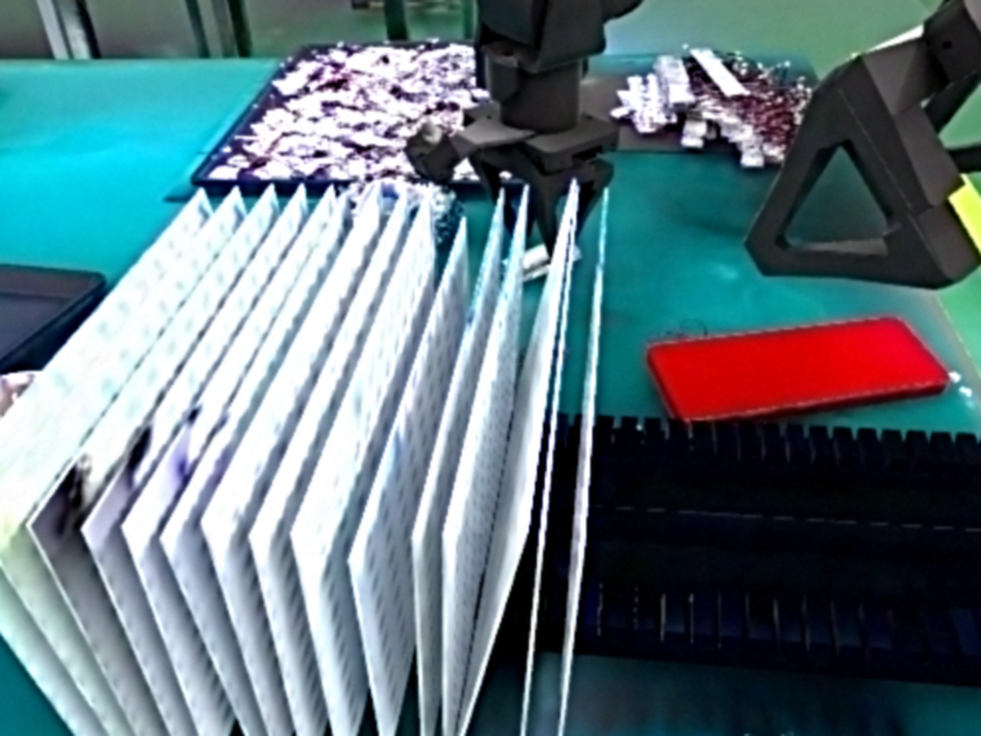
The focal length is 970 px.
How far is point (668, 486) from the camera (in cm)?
51.9
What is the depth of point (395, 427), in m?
0.37
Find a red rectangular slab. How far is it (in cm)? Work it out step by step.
Location: (689, 393)
Edge pixels: (657, 389), (935, 357)
Size in the image = √((935 - 657)² + (389 - 357)²) = 280 px
True size ≈ 17.4 cm
Distance = focal length · true size / size in the image = 970 · 17.4 / 280 = 60.3 cm
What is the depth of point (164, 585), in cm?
33.0
